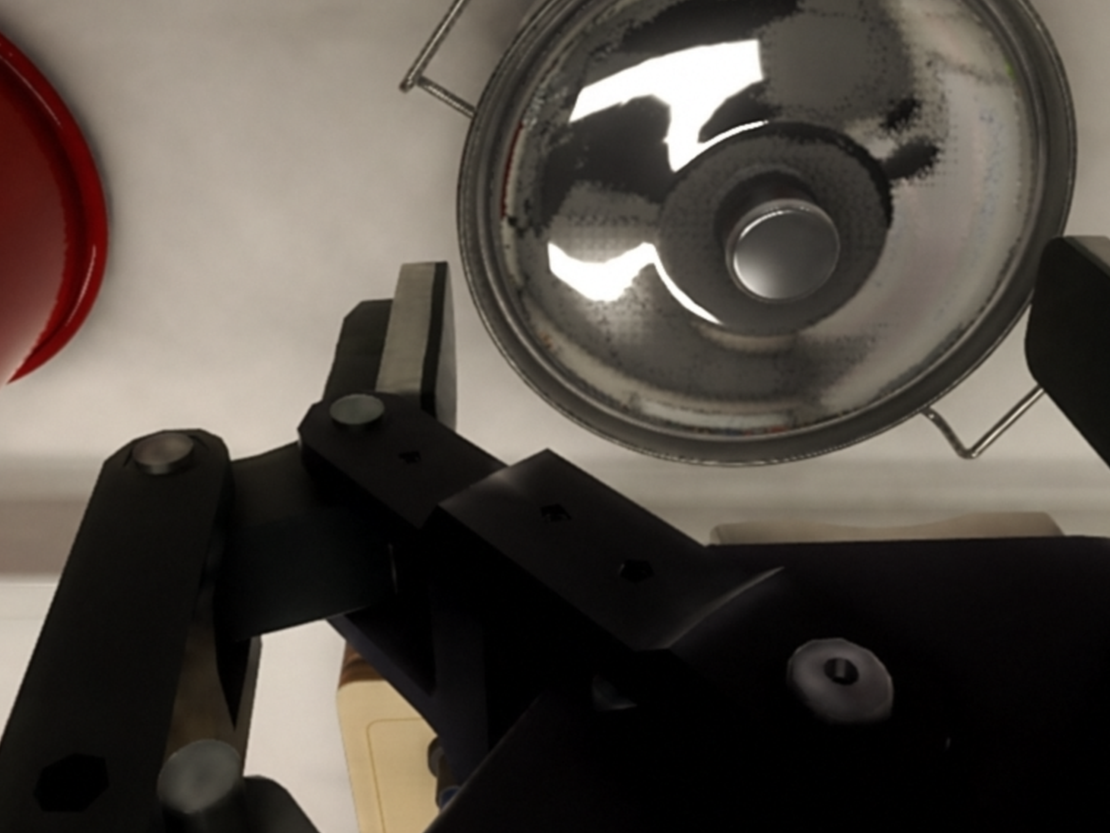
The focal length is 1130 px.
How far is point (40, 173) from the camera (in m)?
0.204
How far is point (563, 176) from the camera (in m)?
0.175
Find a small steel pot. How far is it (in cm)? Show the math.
Position in the image: (1050, 75)
Edge pixels: (457, 188), (1076, 168)
Apparent size = √((1076 - 457)² + (188 - 168)²) = 619 px
True size ≈ 9.9 cm
Depth = focal length × true size / apparent size = 1130 × 9.9 / 619 = 18.1 cm
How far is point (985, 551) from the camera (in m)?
0.095
